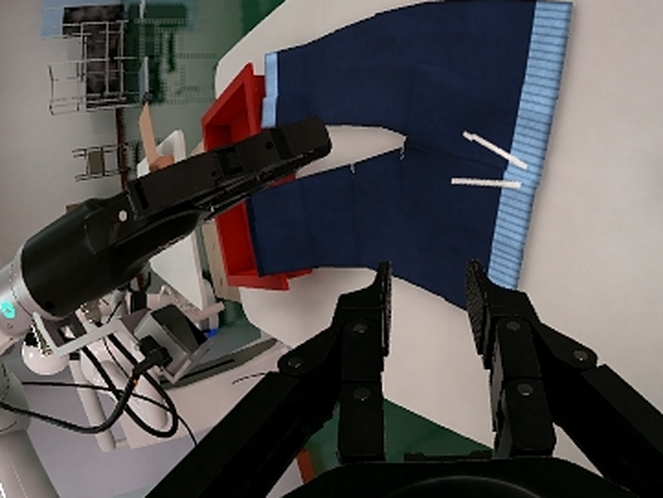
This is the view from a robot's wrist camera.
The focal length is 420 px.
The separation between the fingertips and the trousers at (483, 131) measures 0.229 metres.
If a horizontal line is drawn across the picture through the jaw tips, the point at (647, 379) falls below it.
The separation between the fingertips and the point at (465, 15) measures 0.286 metres.
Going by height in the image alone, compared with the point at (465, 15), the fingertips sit lower.
